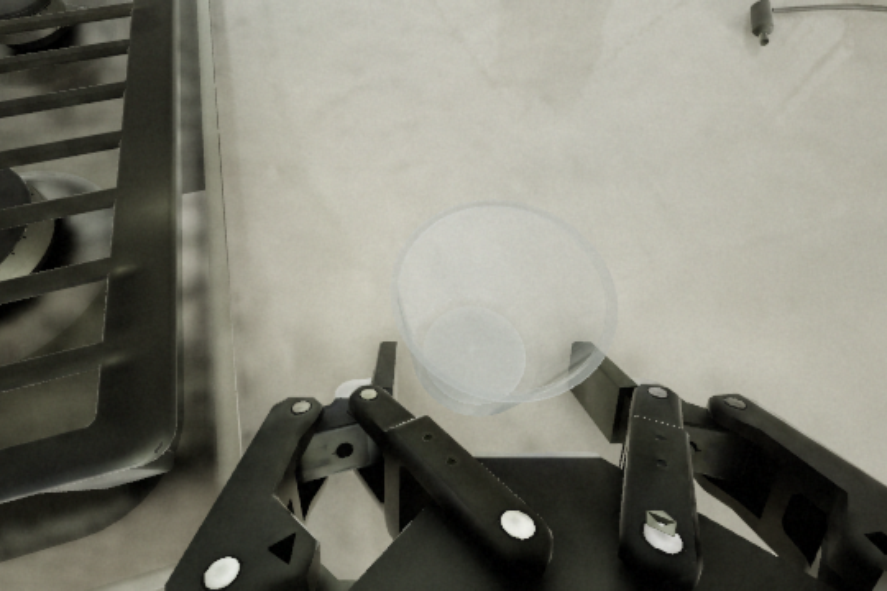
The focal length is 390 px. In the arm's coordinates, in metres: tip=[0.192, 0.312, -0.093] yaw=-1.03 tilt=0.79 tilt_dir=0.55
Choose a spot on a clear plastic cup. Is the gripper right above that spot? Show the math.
Clear plastic cup: pixel (480, 355)
Spot straight below the gripper: (479, 356)
Offset right in the image ≈ 0.000 m
Offset up in the image ≈ 0.000 m
Image right, in the arm's axes = (cos(yaw), sin(yaw)) = (cos(-1.03), sin(-1.03)) = (0.515, -0.857)
Image up, in the arm's axes = (-sin(yaw), cos(yaw)) = (0.857, 0.515)
Move = offset right × image right + offset up × image up = 0.000 × (0.515, -0.857) + 0.000 × (0.857, 0.515) = (0.000, 0.000) m
Target = tip + move = (0.192, 0.312) + (0.000, 0.000) = (0.192, 0.312) m
Distance to move = √(0.000² + 0.000²) = 0.000 m
Lined up (within 0.02 m)? 0.000 < 0.02, so yes
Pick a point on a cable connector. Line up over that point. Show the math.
Cable connector: pixel (764, 13)
Spot straight below the gripper: (479, 356)
Offset right in the image ≈ 0.223 m
Offset up in the image ≈ 0.250 m
Image right, in the arm's axes = (cos(yaw), sin(yaw)) = (cos(-1.03), sin(-1.03)) = (0.515, -0.857)
Image up, in the arm's axes = (-sin(yaw), cos(yaw)) = (0.857, 0.515)
Move = offset right × image right + offset up × image up = 0.223 × (0.515, -0.857) + 0.250 × (0.857, 0.515) = (0.329, -0.062) m
Target = tip + move = (0.192, 0.312) + (0.329, -0.062) = (0.521, 0.250) m
Distance to move = √(0.329² + (-0.062)²) = 0.335 m
Lined up already (within 0.02 m)? 0.335 ≥ 0.02, so no
